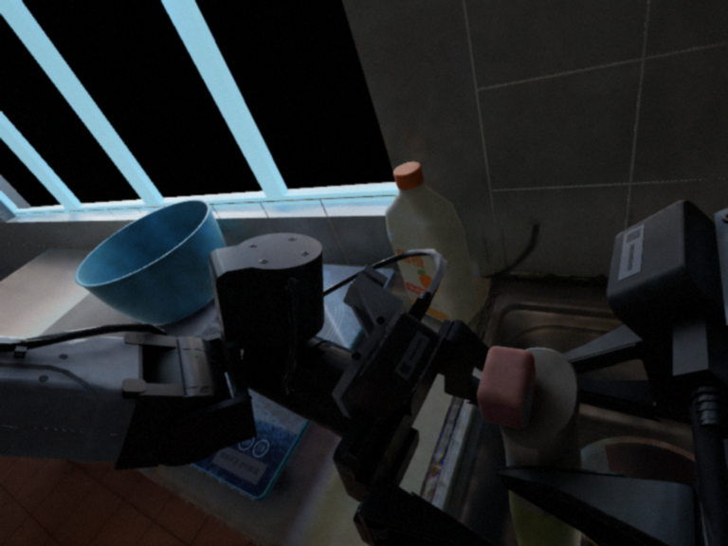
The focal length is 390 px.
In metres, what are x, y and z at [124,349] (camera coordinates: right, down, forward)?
(-0.151, 0.048, 0.245)

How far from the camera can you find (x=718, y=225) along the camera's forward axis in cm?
11.8

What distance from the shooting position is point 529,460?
0.169m

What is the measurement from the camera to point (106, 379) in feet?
0.711

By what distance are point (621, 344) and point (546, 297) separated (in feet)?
1.298

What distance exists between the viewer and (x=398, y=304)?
0.207m

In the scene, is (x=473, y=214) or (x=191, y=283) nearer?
(x=473, y=214)

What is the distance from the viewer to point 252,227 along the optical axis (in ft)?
2.694

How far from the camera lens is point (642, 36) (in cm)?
35.1

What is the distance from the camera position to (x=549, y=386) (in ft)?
0.578

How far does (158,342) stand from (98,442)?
0.224 feet

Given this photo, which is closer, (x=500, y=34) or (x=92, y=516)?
(x=500, y=34)

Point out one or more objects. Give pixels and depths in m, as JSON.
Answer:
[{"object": "blue container", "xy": [161, 292], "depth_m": 0.694}]

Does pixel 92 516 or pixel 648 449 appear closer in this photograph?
pixel 648 449

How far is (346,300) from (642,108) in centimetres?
37.8

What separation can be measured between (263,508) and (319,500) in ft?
0.237

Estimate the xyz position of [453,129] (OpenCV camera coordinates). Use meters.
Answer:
(0.112, -0.180, 0.486)

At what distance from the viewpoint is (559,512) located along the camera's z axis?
6.67 inches
